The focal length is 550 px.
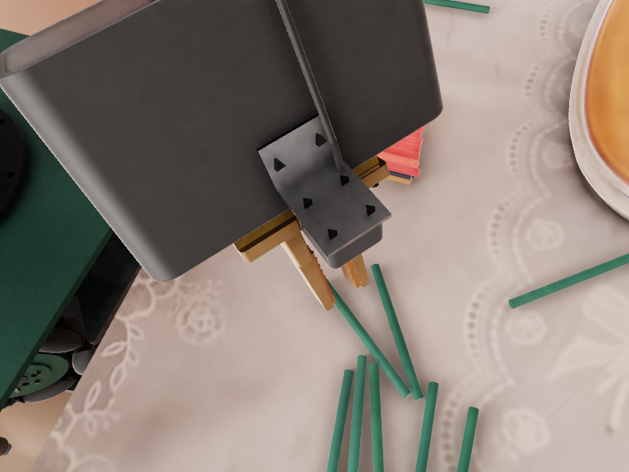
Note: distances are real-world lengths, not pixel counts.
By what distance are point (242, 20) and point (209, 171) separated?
0.167ft

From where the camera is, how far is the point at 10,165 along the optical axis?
0.638 meters

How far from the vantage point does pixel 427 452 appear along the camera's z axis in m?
0.255

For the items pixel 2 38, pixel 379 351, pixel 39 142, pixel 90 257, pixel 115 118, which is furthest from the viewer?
pixel 2 38

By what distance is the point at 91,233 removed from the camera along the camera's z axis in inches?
23.38

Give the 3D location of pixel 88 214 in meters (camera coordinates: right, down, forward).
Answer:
(-0.249, -0.024, 0.607)

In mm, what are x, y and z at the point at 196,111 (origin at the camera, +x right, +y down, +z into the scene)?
(-39, -41, 179)

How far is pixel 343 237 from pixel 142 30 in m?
0.090

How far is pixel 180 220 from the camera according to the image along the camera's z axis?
7.68 inches

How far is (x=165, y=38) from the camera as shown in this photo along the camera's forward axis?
6.49 inches

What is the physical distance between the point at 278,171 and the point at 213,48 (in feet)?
0.159

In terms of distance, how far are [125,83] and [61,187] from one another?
518mm

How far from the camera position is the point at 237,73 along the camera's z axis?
7.08 inches

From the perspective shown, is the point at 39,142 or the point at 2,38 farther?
the point at 2,38

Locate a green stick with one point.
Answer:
(379, 360)

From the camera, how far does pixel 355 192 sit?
19.8 cm

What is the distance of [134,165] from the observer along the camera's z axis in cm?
17.8

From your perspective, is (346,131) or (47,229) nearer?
(346,131)
